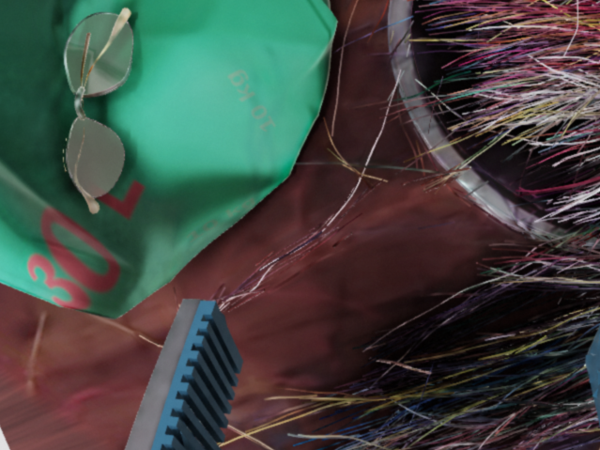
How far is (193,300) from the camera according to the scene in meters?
0.114

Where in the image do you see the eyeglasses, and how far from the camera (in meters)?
(88,155), 0.284 meters

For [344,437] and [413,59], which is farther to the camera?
[413,59]

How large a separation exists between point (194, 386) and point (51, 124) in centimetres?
25.7

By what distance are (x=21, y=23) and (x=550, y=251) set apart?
1.205 feet

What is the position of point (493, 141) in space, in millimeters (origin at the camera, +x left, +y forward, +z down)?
(-123, 296, -56)

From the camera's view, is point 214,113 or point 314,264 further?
point 314,264

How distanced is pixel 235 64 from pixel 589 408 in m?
0.304

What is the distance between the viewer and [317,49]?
10.84 inches

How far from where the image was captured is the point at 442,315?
0.951 ft

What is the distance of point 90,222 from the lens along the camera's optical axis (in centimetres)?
27.9

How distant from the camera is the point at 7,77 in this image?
0.271 metres

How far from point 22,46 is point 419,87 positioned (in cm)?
26.3

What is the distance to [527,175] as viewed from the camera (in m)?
0.288

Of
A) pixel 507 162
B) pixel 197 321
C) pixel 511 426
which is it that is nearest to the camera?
pixel 197 321

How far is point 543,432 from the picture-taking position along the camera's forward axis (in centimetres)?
25.4

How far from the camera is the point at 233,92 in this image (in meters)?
0.293

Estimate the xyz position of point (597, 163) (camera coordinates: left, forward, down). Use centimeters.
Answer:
(-19.1, 27.6, -4.3)
